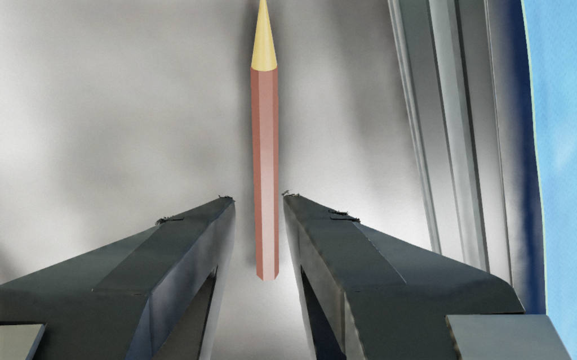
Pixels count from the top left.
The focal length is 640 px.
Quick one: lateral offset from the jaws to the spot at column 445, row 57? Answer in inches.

1.8 inches to the right

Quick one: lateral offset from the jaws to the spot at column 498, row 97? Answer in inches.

2.6 inches to the right

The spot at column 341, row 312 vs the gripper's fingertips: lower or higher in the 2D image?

lower

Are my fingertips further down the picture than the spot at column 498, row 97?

yes

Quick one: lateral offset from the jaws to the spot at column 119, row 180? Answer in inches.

1.7 inches to the left

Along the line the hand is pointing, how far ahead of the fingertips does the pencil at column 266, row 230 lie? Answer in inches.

0.8 inches

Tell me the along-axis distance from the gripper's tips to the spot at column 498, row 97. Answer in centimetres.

2.7 centimetres

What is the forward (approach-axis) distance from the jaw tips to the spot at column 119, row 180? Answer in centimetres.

2.7 centimetres

